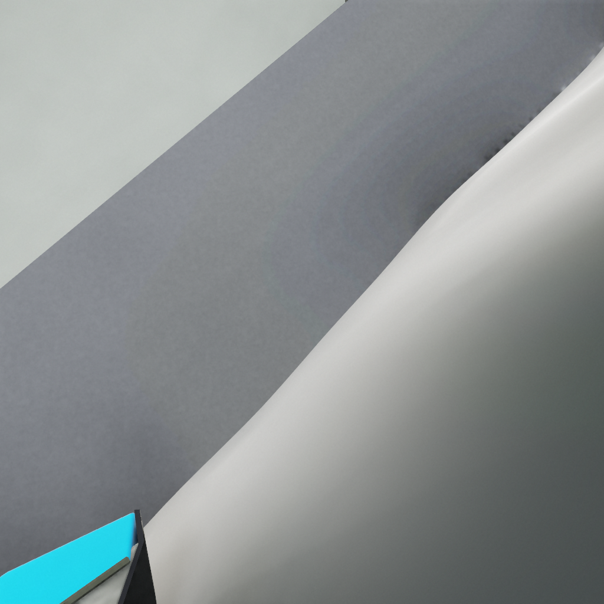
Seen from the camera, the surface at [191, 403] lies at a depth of 23 centimeters.
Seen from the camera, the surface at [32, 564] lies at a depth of 7 centimeters.
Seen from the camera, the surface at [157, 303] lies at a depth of 23 centimeters.
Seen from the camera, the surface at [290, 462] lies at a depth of 13 centimeters.
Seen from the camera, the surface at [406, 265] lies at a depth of 20 centimeters.
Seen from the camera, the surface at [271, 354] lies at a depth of 24 centimeters.
